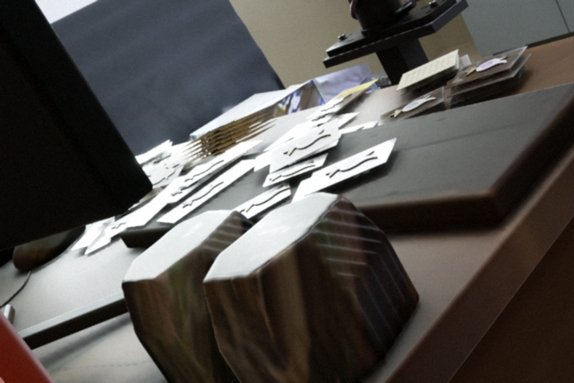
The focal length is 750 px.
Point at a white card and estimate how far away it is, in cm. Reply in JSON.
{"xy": [322, 177], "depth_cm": 49.8}
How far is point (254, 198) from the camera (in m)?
0.550
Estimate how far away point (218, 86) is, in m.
1.634
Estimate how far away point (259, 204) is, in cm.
52.7
